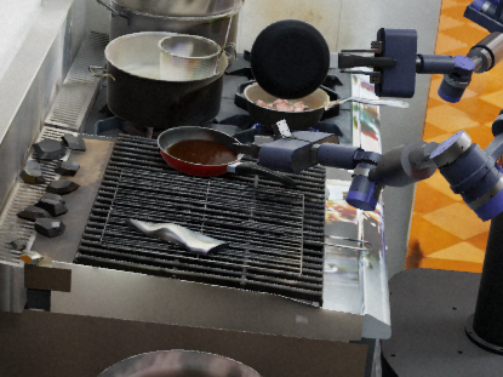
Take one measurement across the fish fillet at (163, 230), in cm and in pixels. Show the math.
True size ≈ 18.4 cm
Opposite edges: (129, 218), (218, 250)
Apparent size = sqrt((218 - 129)^2 + (250 - 218)^2) = 95 px
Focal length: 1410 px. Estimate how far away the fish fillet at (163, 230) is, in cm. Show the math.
Depth = focal length * true size / apparent size = 1410 * 18.4 / 95 = 273.1 cm
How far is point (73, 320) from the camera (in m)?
2.625
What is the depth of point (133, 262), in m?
2.613
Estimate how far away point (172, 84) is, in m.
3.077
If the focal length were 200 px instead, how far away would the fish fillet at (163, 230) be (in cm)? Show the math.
Depth = focal length * true size / apparent size = 200 * 18.4 / 95 = 38.7 cm
